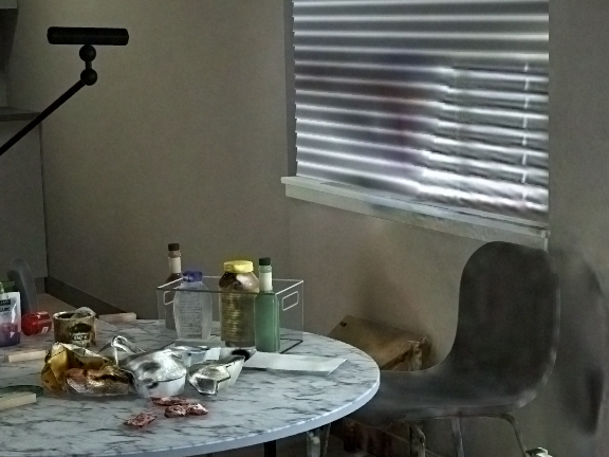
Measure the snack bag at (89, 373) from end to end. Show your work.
Real span: about 14.6 cm
Opposite edges: (45, 363), (128, 382)
Span in the image = sqrt((128 - 45)^2 + (382 - 363)^2) = 85 px
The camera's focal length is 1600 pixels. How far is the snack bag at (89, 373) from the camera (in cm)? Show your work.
Depth = focal length * real span / span in the image = 1600 * 14.6 / 85 = 274.8 cm
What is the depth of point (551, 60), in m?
3.93
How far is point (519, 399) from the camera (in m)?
3.77
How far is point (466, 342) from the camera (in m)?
4.12
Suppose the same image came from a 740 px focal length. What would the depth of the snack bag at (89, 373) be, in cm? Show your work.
Depth = focal length * real span / span in the image = 740 * 14.6 / 85 = 127.1 cm
